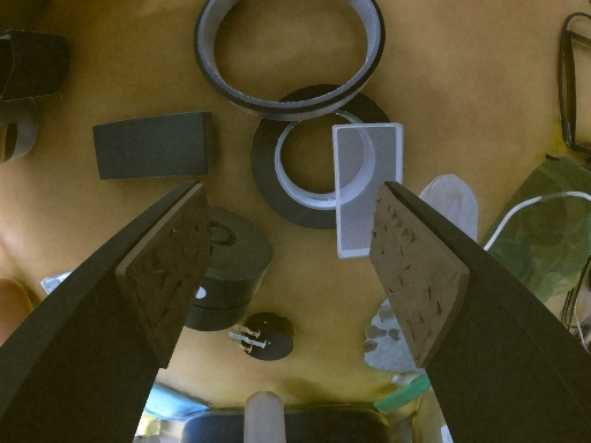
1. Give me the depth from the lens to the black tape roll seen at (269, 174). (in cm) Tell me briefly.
Roughly 12.2 cm.
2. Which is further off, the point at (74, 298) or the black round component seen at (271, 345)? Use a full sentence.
The farther one is the black round component seen at (271, 345).
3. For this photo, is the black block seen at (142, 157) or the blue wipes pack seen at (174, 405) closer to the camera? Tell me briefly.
Should be the black block.
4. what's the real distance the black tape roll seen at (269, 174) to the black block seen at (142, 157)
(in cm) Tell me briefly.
~6.5 cm
